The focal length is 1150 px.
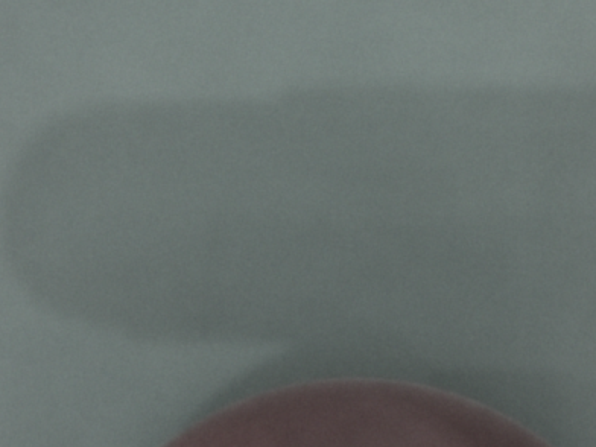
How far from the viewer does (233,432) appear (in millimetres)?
103

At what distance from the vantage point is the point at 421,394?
0.107 metres

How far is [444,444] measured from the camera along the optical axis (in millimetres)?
99

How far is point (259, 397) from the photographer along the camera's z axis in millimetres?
110

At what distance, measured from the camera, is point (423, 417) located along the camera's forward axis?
10.2 centimetres
